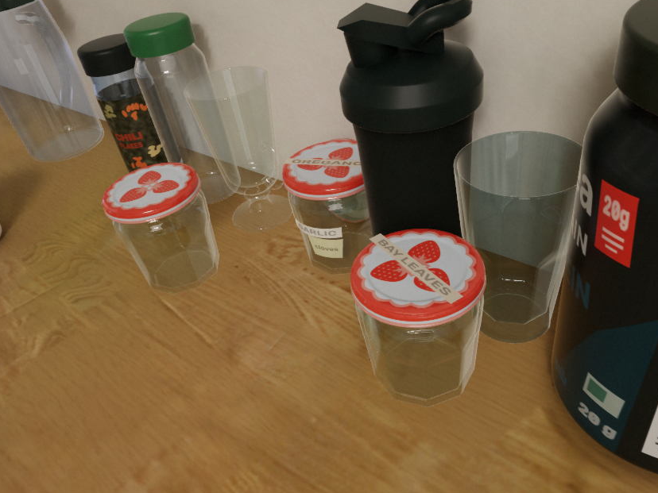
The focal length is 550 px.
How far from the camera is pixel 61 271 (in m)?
0.554

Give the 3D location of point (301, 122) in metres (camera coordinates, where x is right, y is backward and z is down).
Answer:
(-0.027, -0.550, -0.123)

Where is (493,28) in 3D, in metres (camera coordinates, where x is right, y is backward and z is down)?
(0.109, -0.366, -0.144)

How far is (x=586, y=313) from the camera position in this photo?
283mm

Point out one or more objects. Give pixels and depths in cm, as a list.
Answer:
- clear pitcher [15, 64]: 67.6 cm
- glass jar [180, 262]: 47.7 cm
- tall clear glass [228, 131]: 48.5 cm

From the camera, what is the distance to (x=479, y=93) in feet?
1.119

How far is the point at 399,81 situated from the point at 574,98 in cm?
12.2

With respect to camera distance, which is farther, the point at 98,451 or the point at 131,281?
the point at 131,281

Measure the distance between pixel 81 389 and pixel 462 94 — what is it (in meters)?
0.350

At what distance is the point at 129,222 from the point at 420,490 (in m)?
0.295

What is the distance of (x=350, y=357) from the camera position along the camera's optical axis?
16.07 inches

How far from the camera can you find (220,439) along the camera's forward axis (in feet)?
1.213

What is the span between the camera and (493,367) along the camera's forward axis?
1.250ft

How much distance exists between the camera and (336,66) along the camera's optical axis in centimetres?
47.7

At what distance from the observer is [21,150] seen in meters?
0.816

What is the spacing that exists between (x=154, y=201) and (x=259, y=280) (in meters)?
0.114

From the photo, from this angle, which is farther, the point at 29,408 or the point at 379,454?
the point at 29,408

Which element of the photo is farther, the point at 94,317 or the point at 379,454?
the point at 94,317
